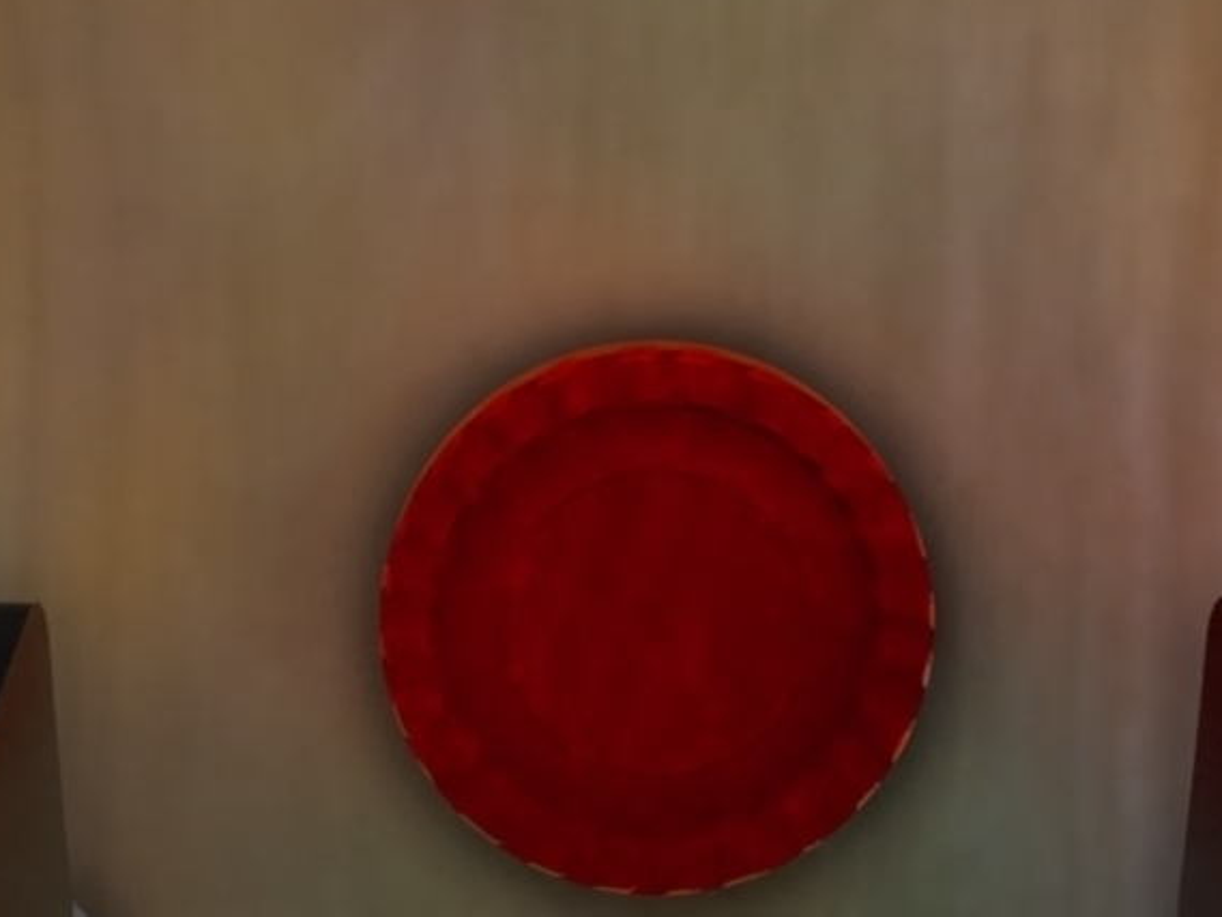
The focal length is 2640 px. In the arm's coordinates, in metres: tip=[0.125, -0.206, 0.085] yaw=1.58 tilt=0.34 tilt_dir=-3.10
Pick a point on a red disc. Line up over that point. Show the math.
Red disc: at (694, 619)
Going straight down, the gripper lands at: (609, 592)
Gap right in the image ≈ 0.005 m
Gap up in the image ≈ -0.001 m
Image right, in the arm's axes = (cos(yaw), sin(yaw)) = (cos(1.58), sin(1.58)) = (-0.009, 1.000)
Image up, in the arm's axes = (-sin(yaw), cos(yaw)) = (-1.000, -0.009)
Move = gap right × image right + gap up × image up = 0.005 × (-0.009, 1.000) + (-0.001) × (-1.000, -0.009) = (0.001, 0.005) m
New position = tip + move = (0.125, -0.206) + (0.001, 0.005) = (0.126, -0.201) m
Length of the move = √(0.001² + 0.005²) = 0.005 m
Lined up before the move (within 0.02 m)? 0.005 < 0.02, so yes
